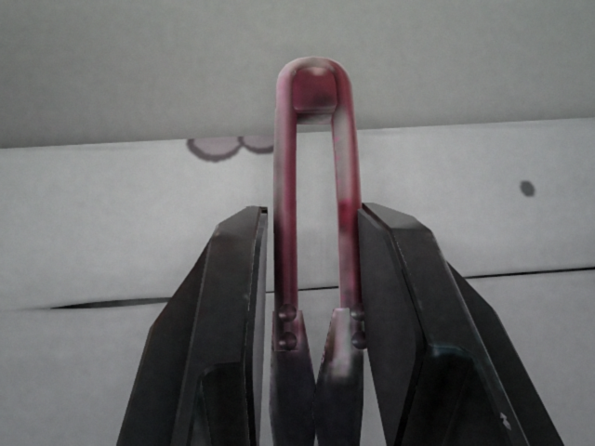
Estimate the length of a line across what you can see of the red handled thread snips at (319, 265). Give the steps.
True span: about 8.5 cm
Opposite edges: (316, 436), (323, 57)
Apparent span = sqrt((323 - 316)^2 + (436 - 57)^2) = 379 px
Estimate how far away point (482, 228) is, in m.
0.134
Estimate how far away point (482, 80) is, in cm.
16.0
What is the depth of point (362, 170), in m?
0.140
